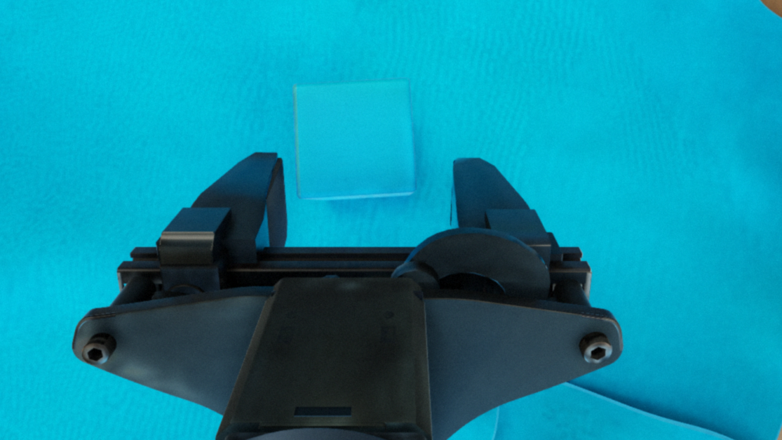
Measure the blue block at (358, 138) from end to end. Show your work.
Physical size ~ 3.0 cm
Opposite edges: (294, 142), (413, 136)
Size in pixels = sqrt((413 - 294)**2 + (142 - 136)**2) = 119 px
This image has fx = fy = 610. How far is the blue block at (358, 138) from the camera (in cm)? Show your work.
Distance = focal length * physical size / size in pixels = 610 * 3.0 / 119 = 15.4 cm
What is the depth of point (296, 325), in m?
0.10
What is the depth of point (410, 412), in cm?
8.1
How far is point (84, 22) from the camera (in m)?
0.22
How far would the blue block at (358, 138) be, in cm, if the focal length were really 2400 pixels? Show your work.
Distance = focal length * physical size / size in pixels = 2400 * 3.0 / 119 = 60.5 cm
